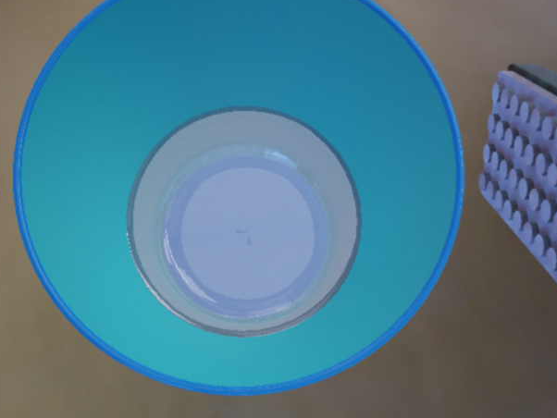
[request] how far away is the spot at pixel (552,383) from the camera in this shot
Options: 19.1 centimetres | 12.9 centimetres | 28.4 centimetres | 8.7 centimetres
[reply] 19.1 centimetres
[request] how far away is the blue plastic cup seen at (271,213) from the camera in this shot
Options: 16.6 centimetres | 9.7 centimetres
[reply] 16.6 centimetres
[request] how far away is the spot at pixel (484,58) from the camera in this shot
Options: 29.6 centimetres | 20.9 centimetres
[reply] 20.9 centimetres
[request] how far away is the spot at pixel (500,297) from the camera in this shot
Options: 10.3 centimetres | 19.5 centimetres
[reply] 19.5 centimetres
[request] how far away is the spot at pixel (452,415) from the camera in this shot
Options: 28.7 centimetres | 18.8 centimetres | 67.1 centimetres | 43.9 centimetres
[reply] 18.8 centimetres
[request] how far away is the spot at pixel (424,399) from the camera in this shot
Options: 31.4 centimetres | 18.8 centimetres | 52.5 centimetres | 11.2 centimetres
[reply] 18.8 centimetres
